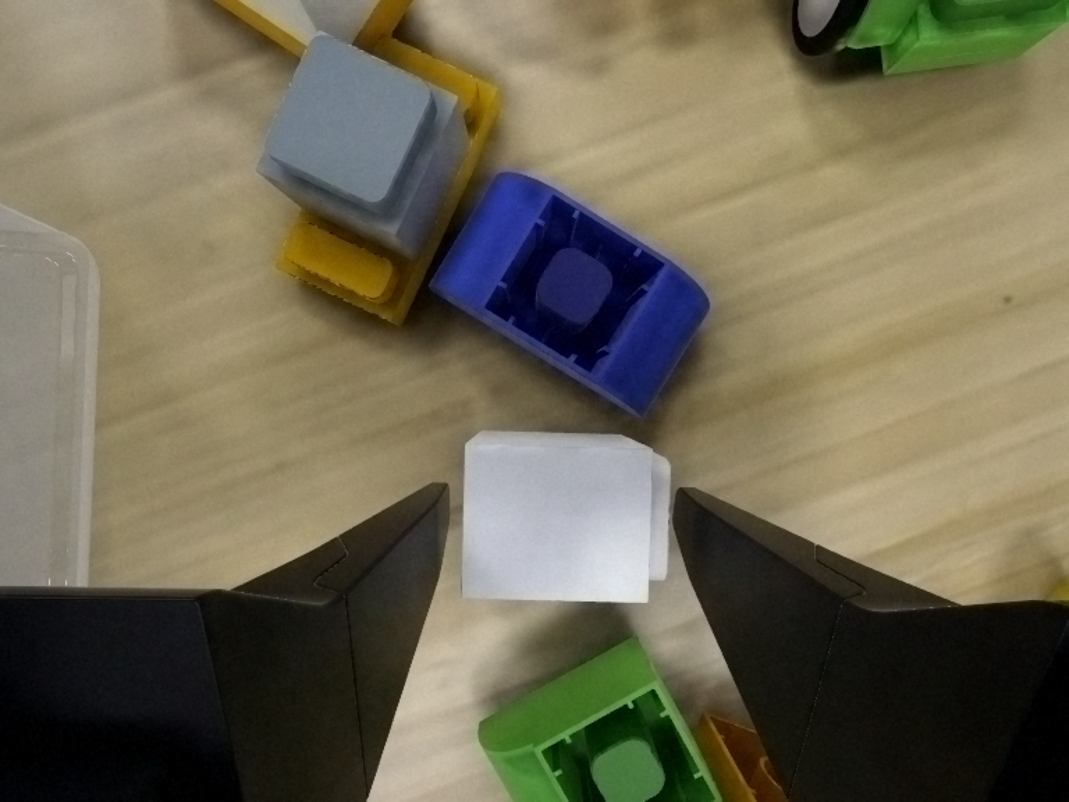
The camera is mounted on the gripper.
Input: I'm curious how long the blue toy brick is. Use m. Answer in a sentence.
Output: A ruler laid along the blue toy brick would read about 0.059 m.
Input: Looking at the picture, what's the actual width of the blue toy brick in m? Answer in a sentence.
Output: Width-wise, the blue toy brick comes in at 0.033 m.
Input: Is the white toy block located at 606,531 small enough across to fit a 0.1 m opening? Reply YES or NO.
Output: YES.
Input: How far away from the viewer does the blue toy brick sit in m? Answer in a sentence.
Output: The range from the camera to the blue toy brick is 0.117 m.
